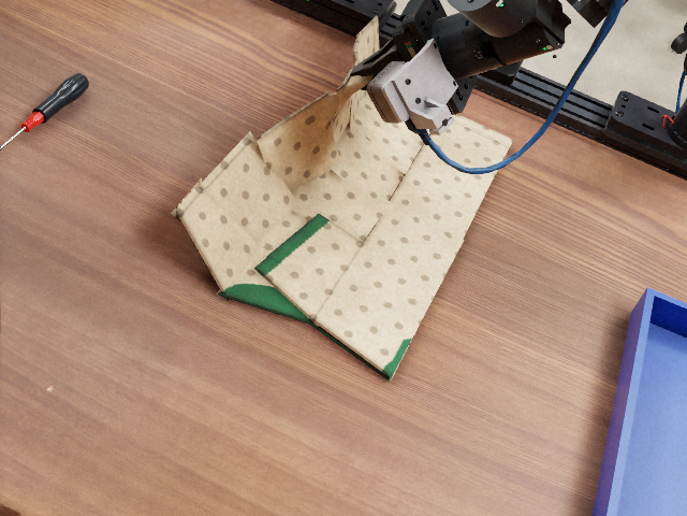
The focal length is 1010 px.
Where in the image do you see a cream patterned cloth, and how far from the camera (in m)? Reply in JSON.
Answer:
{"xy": [319, 177], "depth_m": 1.018}

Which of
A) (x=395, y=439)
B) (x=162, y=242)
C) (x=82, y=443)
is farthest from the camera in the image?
(x=162, y=242)

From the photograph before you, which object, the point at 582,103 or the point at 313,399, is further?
the point at 582,103

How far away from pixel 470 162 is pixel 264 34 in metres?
0.30

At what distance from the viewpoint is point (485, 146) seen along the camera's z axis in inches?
44.78

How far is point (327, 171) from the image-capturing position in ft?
3.36

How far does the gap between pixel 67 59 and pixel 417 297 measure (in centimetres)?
46.8

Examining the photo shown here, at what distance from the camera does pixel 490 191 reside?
110.0 centimetres

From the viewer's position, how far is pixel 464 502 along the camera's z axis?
2.695ft

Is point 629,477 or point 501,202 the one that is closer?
point 629,477

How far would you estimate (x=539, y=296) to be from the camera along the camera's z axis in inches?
39.58

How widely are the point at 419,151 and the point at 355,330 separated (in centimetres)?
27.9

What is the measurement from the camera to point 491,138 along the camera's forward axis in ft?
3.77

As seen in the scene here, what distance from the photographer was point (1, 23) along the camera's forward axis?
3.650ft

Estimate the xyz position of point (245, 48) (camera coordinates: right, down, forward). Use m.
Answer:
(-0.115, -0.244, 1.180)

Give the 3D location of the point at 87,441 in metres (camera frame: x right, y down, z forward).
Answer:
(-0.199, 0.142, 0.784)

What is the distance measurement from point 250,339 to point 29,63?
420 millimetres

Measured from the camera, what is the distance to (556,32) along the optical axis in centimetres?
86.3
